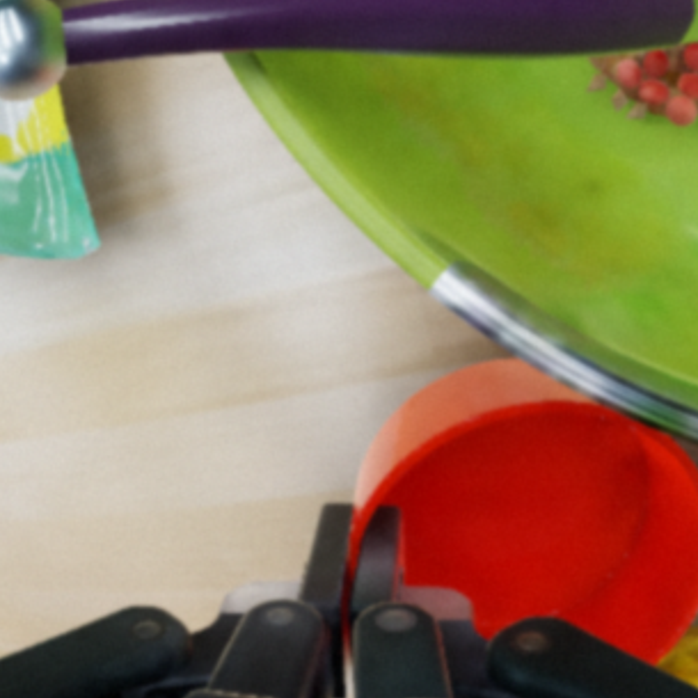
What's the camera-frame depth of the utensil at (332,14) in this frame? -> Roughly 6.3 cm.
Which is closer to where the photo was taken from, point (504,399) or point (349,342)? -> Point (504,399).
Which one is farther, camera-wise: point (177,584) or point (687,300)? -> Point (177,584).
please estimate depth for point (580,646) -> Roughly 8.5 cm.
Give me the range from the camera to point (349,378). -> Roughly 17.1 cm.
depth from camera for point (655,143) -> Roughly 12.6 cm.
